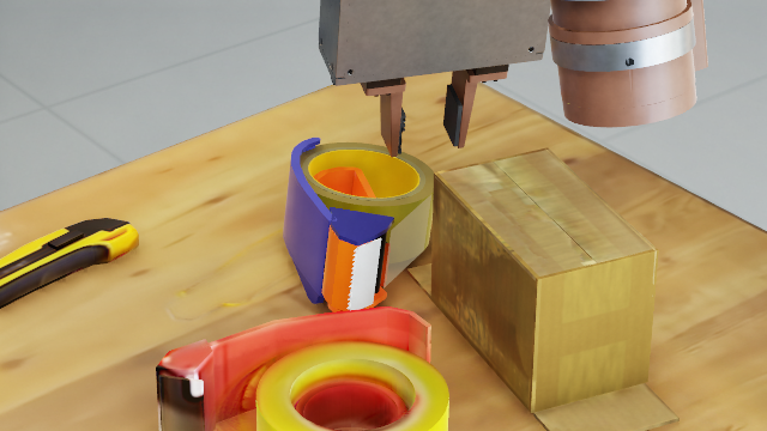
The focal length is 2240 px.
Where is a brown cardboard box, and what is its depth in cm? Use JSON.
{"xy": [520, 295], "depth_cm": 135.4}
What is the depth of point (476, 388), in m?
1.404
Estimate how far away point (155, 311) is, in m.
1.477
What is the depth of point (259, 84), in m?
3.496
